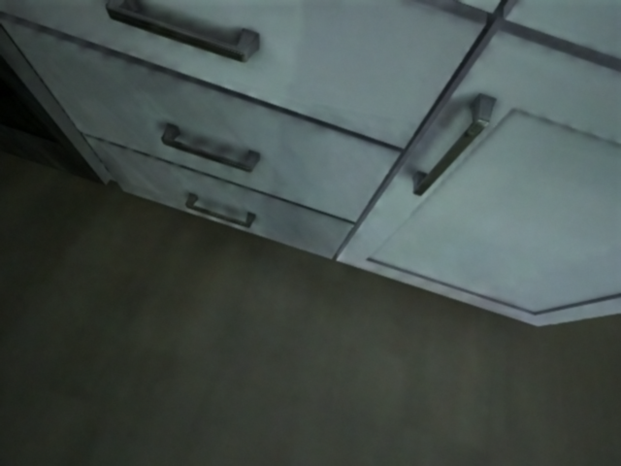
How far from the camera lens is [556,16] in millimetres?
238

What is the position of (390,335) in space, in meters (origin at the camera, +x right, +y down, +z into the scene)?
(0.212, 0.271, 0.844)

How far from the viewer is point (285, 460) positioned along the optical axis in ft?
2.29

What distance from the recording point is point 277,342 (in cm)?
79.4

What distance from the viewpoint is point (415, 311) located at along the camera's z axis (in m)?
0.88

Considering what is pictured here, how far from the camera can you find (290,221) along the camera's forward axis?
661mm

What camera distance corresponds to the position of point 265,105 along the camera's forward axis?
40.2 centimetres

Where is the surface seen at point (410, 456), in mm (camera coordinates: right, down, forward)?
(233, 518, 738)

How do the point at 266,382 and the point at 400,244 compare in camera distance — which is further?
the point at 266,382

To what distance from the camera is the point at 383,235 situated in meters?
0.60

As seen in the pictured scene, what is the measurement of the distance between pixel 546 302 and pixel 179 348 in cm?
82.7

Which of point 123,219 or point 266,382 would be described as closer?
point 266,382

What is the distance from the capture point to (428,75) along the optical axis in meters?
0.30

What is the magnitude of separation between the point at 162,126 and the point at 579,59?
1.665 feet

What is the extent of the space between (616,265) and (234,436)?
785 mm

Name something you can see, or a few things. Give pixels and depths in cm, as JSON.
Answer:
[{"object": "drawer", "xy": [149, 182], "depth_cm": 68.1}]

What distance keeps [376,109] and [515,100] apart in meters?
0.13
